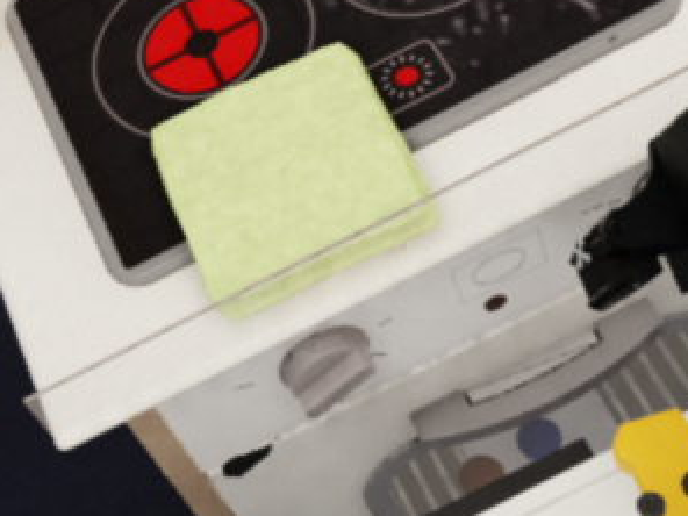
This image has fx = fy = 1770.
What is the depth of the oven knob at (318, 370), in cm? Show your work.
Physical span ≈ 4.2 cm
Opposite edges: (292, 392), (365, 334)
Apparent span = √((365 - 292)² + (392 - 334)²) = 93 px
Depth = focal length × physical span / apparent span = 1770 × 4.2 / 93 = 79.9 cm
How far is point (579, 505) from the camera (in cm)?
66.4
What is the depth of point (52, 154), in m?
0.862
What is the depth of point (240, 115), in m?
0.817
